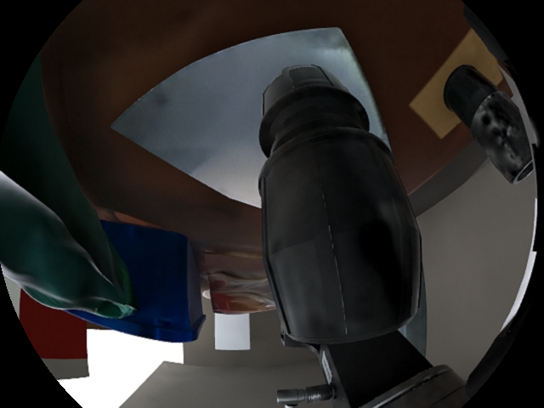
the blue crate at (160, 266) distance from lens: 24.4 centimeters.
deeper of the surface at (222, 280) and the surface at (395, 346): The surface at (222, 280).
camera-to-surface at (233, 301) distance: 36.9 centimeters.
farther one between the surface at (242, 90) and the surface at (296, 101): The surface at (242, 90).
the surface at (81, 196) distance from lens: 13.8 centimeters.
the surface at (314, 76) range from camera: 6.2 centimeters.
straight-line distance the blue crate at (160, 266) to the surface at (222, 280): 11.4 centimeters.
